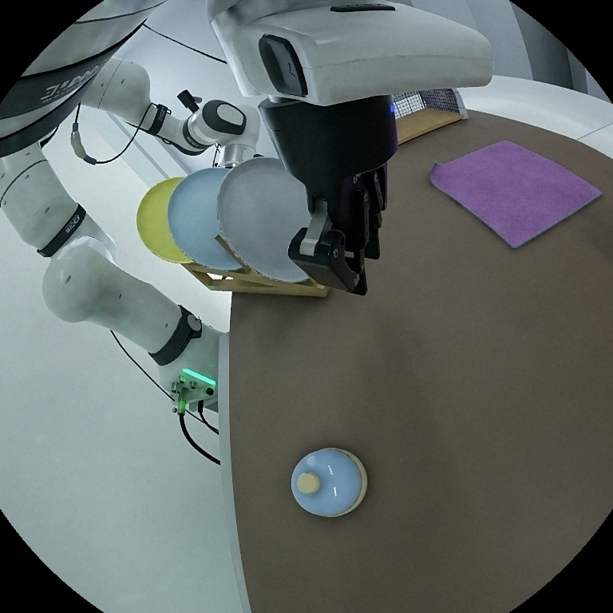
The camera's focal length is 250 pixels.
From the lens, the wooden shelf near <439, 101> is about forty-nine centimetres away.
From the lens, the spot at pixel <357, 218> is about sixteen centimetres away.
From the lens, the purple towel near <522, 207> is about twenty-four centimetres away.
